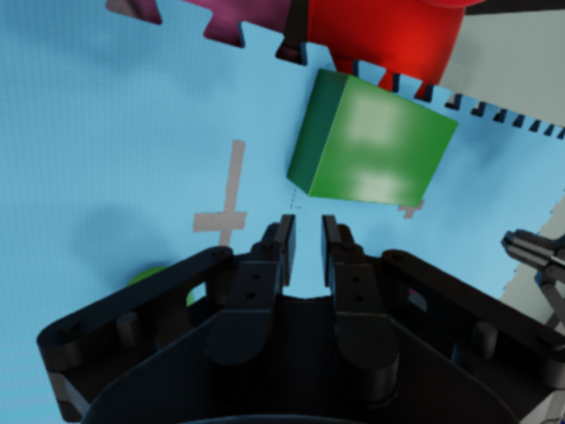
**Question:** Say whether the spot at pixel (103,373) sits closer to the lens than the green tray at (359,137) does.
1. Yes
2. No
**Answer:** 1

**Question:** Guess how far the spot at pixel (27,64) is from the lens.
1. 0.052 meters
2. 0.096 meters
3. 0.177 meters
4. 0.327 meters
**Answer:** 3

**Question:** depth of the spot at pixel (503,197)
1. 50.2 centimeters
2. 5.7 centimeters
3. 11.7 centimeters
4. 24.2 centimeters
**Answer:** 1

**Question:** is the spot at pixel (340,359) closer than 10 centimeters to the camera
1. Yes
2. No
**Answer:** 1

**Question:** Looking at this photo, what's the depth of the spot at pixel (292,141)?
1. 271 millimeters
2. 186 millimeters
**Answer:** 1

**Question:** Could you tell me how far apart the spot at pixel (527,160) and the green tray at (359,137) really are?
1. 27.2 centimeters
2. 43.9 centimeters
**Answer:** 2

